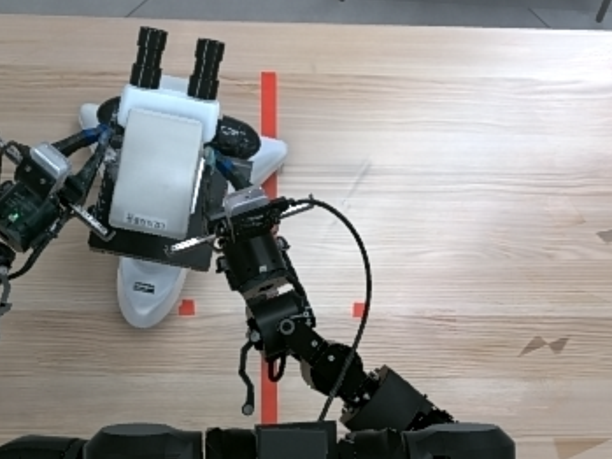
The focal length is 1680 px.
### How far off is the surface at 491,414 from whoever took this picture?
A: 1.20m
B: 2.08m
B

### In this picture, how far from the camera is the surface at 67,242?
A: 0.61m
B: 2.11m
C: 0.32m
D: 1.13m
B

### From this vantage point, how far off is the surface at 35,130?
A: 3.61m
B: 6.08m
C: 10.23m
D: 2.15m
D

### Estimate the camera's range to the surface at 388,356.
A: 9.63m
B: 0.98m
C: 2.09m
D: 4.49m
C

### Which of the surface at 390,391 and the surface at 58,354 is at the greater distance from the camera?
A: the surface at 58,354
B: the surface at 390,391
A

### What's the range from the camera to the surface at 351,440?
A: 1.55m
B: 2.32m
A

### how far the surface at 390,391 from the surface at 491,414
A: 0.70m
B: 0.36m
B

